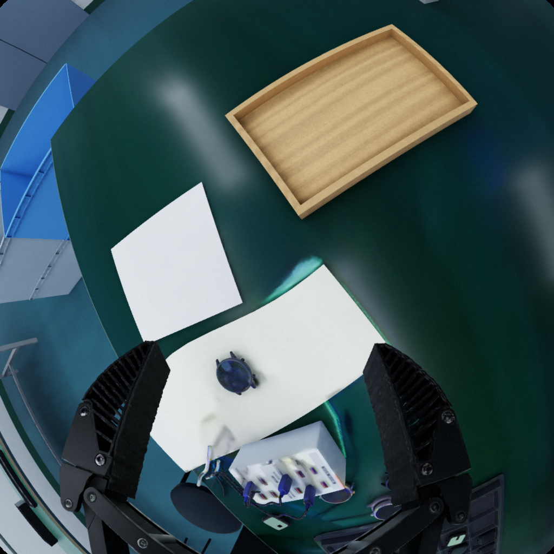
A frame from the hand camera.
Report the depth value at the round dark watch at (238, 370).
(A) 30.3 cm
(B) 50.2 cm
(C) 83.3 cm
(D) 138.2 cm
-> (A) 30.3 cm
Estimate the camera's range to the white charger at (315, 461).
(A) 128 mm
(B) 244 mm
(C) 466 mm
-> (B) 244 mm
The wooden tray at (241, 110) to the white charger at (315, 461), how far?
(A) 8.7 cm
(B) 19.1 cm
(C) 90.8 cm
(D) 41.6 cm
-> (D) 41.6 cm
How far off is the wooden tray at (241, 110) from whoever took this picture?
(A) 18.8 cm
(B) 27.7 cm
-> (B) 27.7 cm
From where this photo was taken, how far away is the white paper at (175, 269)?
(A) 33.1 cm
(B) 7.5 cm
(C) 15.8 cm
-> (A) 33.1 cm
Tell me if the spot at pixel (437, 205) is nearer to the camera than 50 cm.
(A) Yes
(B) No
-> (A) Yes
